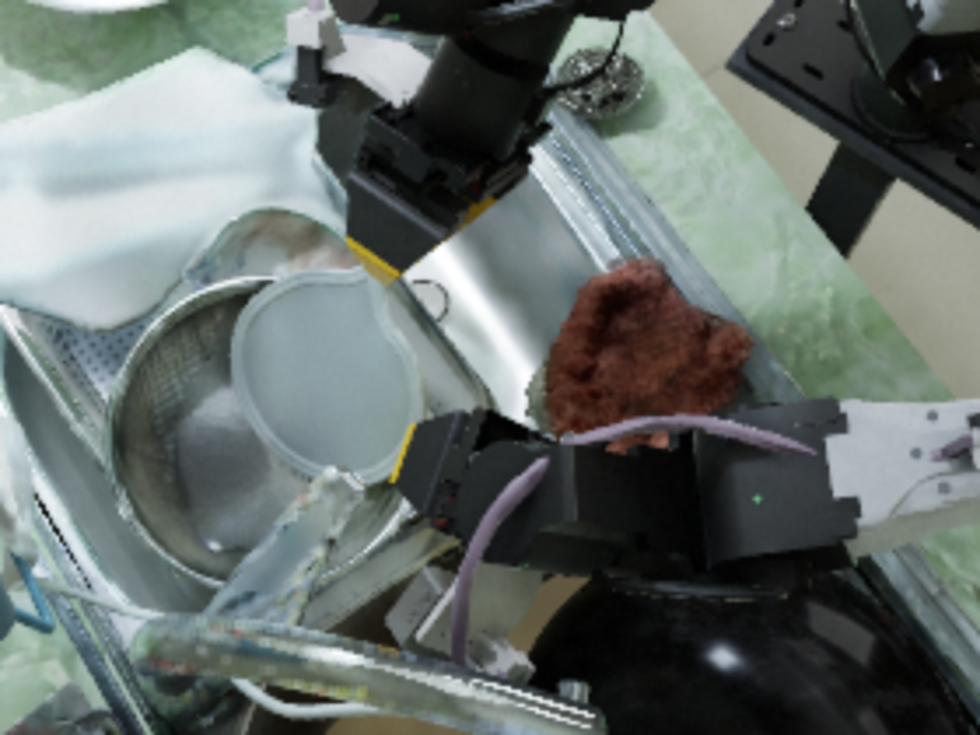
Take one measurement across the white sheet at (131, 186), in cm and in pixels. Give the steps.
Real size ≈ 13.5 cm
Edge pixels: (96, 91), (171, 293)
Size in pixels = √((171 − 96)² + (293 − 91)²) = 215 px
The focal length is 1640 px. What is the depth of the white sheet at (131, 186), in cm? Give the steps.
Distance = focal length × real size ÷ size in pixels = 1640 × 13.5 ÷ 215 = 103.0 cm
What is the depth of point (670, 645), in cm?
94.1
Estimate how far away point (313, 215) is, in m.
1.024
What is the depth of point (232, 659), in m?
0.724
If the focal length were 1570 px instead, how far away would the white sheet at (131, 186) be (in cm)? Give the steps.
Distance = focal length × real size ÷ size in pixels = 1570 × 13.5 ÷ 215 = 98.6 cm
